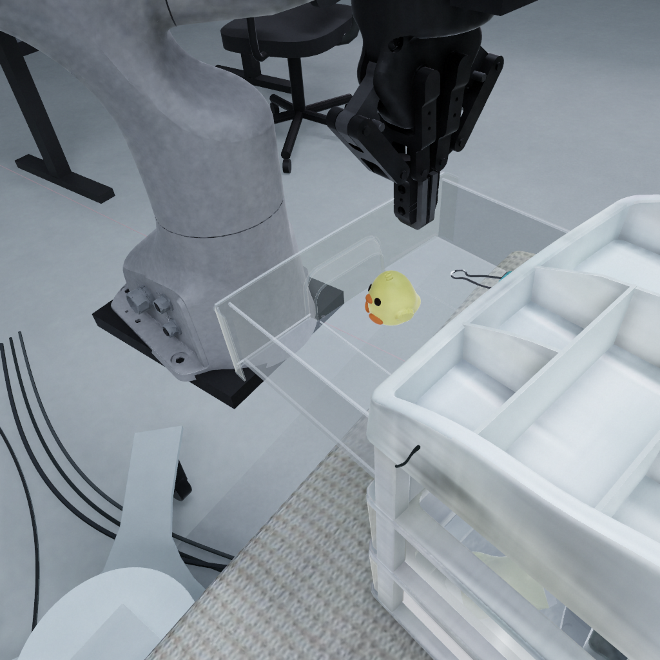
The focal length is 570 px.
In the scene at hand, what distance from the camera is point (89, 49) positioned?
1.125ft

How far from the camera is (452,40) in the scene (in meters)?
0.306

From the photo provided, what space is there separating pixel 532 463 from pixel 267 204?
297 mm

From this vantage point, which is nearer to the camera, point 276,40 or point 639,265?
point 639,265

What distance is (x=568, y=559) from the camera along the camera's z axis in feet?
0.604

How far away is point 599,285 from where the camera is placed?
0.268m

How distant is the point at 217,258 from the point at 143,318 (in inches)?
6.50

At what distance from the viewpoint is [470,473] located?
0.203 metres

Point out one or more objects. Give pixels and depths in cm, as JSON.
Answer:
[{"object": "yellow rubber duck", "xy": [402, 305], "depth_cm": 37.0}]

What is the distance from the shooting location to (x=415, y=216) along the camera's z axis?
14.63 inches

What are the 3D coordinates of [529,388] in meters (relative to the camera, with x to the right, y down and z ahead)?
(0.077, 0.023, 0.219)

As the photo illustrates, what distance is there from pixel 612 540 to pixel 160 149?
357mm

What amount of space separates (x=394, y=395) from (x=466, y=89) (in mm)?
213

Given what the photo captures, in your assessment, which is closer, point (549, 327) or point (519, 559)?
point (519, 559)

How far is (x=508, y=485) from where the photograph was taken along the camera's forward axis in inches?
7.43

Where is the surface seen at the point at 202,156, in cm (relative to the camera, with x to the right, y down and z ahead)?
(-8.9, -12.1, 39.7)

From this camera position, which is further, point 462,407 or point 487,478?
point 462,407

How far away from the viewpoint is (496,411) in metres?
0.209
